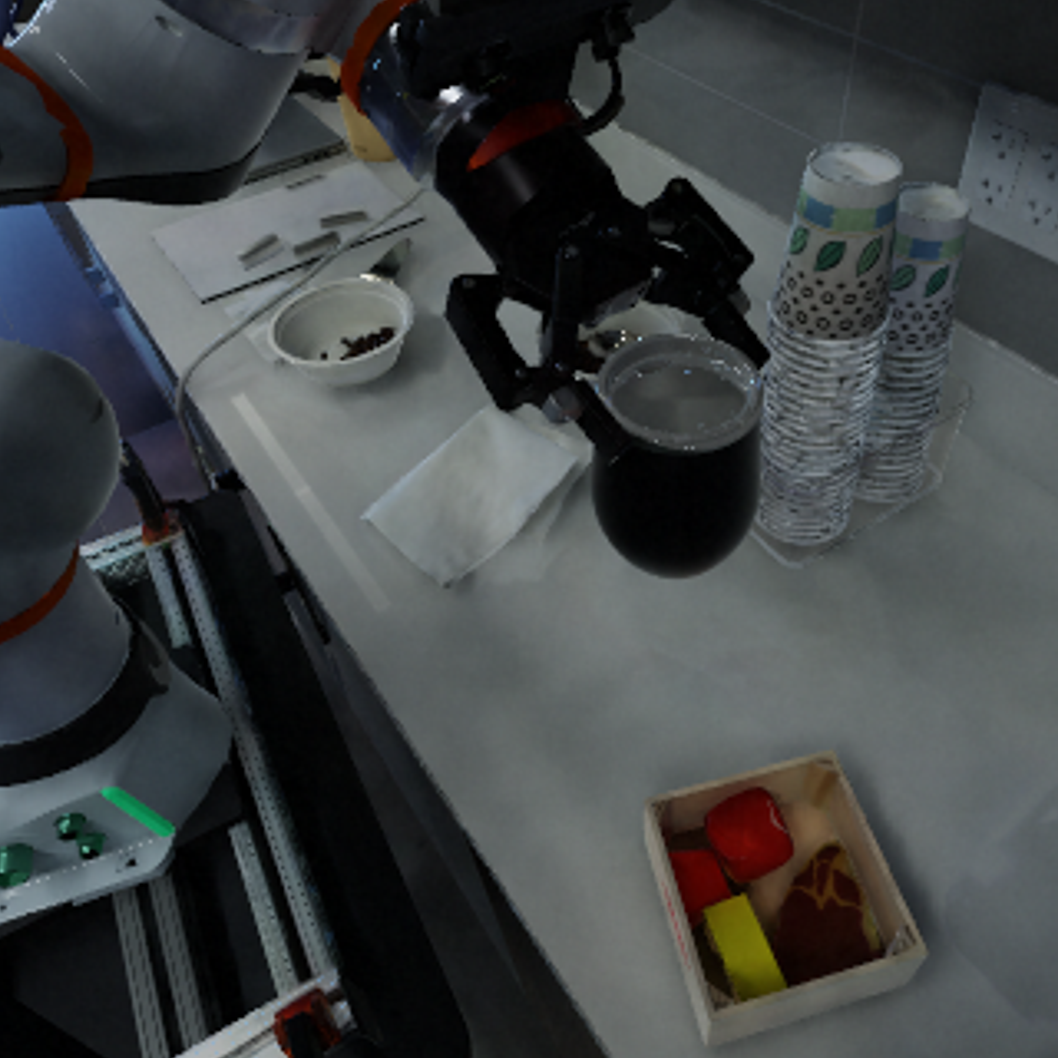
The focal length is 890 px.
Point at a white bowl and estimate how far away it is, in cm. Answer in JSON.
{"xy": [322, 315], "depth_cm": 100.1}
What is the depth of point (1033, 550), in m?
0.789
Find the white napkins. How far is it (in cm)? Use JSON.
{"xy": [447, 530], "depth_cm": 80.1}
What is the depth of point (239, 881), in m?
0.646
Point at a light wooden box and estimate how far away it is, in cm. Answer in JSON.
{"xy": [801, 791], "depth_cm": 62.2}
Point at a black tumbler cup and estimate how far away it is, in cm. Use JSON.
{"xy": [682, 490], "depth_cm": 40.9}
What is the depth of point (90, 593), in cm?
52.5
